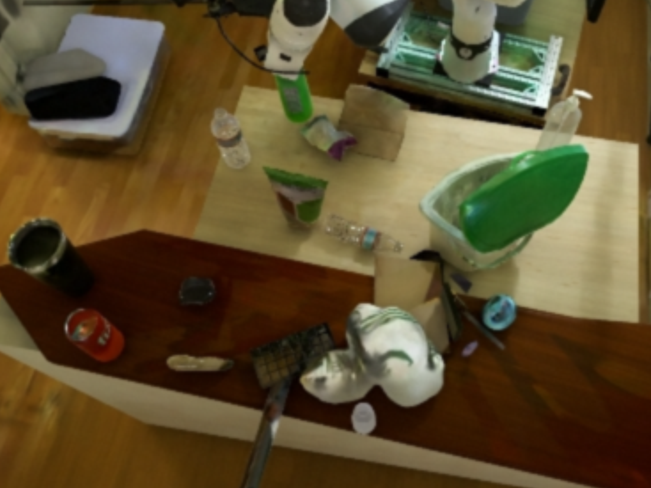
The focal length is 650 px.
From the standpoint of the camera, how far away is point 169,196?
266.4 cm

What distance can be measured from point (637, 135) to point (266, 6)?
2.036 metres

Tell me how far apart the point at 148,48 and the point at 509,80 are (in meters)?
1.618

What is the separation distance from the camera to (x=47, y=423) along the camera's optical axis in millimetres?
2330

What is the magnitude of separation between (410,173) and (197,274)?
57.4 centimetres

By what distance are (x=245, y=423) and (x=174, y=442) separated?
0.540 metres

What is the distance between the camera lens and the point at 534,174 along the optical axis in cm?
111.0

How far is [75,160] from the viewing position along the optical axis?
276.7 centimetres

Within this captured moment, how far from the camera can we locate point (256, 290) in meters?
1.352

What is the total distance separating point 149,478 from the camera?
2223 millimetres

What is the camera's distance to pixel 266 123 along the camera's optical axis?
169.5 cm

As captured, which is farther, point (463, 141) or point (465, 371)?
point (463, 141)

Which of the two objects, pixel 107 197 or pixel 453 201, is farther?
pixel 107 197

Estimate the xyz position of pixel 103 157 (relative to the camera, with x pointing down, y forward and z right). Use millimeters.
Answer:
(-355, 2765, -891)

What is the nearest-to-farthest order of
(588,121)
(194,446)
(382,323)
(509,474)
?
1. (382,323)
2. (509,474)
3. (194,446)
4. (588,121)

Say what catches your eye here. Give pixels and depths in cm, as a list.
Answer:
- bin (547,181): 114.3 cm
- travel mug (61,258): 123.9 cm
- brown paper bag (373,126): 166.3 cm

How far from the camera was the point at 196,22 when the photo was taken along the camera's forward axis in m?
3.039

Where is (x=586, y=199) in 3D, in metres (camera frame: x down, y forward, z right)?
(-0.110, 1.530, 0.644)
